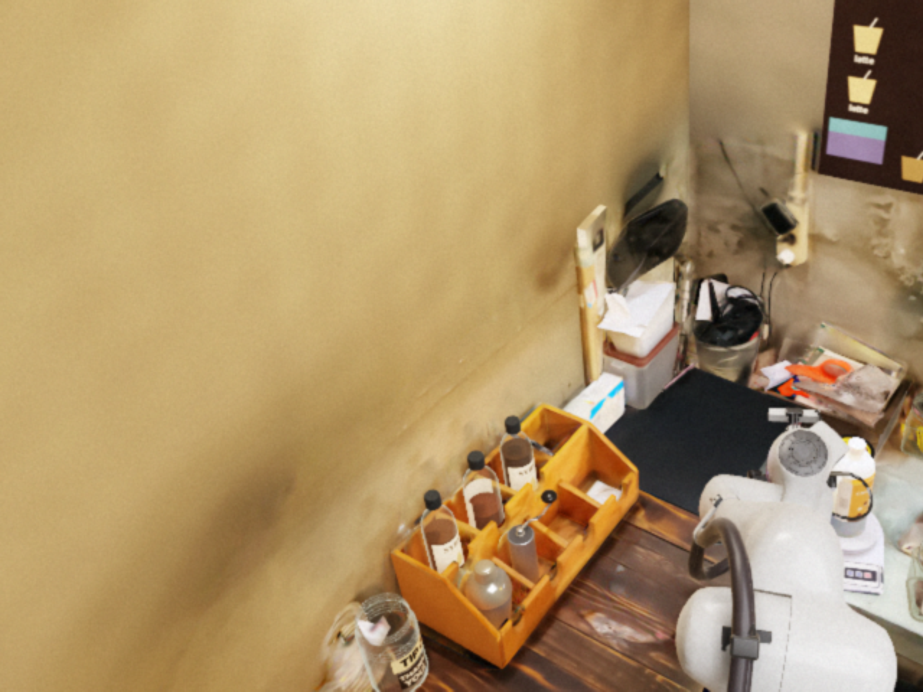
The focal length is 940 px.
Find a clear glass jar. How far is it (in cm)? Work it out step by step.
Location: (387, 655)
Edges: (360, 652), (421, 636)
Size in pixels = √((421 - 360)² + (652 - 636)²) = 63 px
True size ≈ 10.2 cm
Depth = focal length · true size / size in pixels = 940 · 10.2 / 63 = 152.2 cm
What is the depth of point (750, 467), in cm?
196.9
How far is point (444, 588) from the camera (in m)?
1.584
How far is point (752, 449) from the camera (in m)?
2.013
